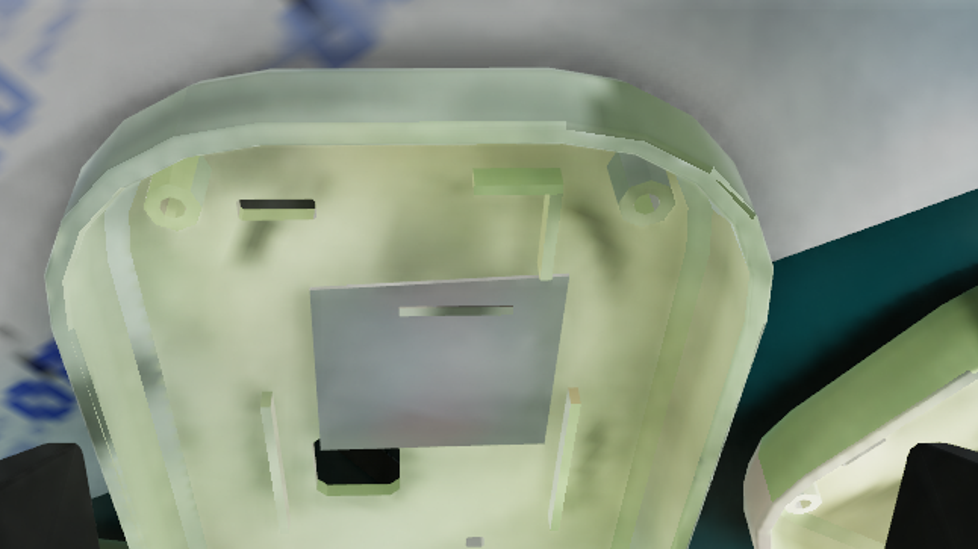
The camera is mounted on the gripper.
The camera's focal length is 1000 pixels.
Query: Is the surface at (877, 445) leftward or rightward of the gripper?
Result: right
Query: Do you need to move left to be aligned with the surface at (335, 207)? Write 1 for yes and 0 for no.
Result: 1
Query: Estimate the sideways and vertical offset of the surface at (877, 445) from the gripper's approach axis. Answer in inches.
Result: right 1.9, down 0.5
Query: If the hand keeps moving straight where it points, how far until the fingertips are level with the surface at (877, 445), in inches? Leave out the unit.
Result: 1.2
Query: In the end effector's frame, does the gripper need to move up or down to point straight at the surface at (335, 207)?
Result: up
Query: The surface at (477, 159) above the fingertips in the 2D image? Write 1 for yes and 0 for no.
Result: 1
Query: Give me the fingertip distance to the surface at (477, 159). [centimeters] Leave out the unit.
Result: 3.0
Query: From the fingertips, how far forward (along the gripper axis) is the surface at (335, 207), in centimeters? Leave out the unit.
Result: 0.6
